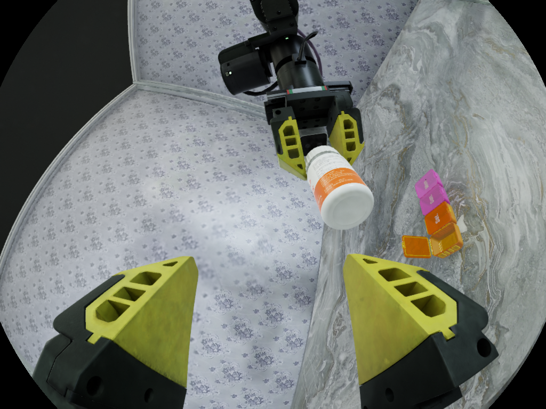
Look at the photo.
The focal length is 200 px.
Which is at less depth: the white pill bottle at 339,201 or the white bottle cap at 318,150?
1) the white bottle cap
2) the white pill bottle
2
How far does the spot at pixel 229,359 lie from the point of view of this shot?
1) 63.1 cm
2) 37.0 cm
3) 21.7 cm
2
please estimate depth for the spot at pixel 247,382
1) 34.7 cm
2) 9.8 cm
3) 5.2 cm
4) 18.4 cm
1
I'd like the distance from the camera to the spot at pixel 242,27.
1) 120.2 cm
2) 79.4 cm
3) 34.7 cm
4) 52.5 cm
4
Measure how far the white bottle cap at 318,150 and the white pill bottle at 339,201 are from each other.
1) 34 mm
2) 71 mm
2
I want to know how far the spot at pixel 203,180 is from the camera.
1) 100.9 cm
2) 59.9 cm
2
